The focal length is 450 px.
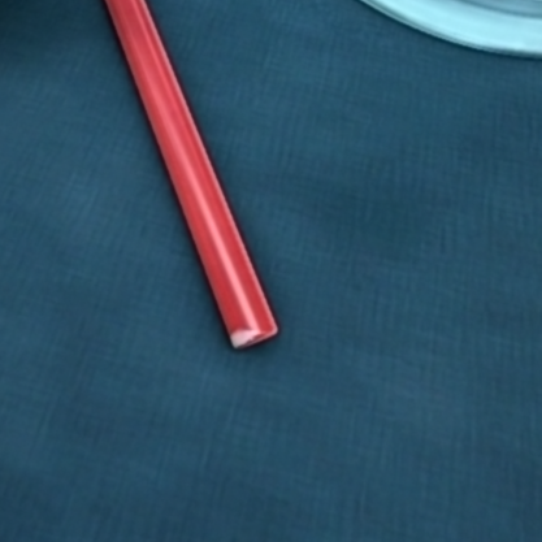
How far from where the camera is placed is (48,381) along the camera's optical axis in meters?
0.138

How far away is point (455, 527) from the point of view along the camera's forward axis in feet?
0.493

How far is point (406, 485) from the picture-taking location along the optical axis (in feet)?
0.493

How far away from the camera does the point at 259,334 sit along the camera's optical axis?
13.8cm

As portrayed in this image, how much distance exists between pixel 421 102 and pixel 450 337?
95 millimetres

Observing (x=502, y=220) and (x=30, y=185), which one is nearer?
(x=30, y=185)

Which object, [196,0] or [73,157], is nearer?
[73,157]

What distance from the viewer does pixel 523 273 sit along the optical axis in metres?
0.175

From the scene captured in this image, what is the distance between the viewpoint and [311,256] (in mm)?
163

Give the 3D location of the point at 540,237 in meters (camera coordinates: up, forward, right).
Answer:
(0.015, 0.181, 0.100)

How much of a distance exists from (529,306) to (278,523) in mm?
112

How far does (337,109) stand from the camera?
0.590 feet

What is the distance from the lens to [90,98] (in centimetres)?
16.2

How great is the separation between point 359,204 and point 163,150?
0.075 m

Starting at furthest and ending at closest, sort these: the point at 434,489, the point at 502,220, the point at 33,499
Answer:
the point at 502,220 > the point at 434,489 > the point at 33,499

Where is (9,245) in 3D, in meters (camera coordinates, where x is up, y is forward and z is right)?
(0.009, 0.144, -0.088)
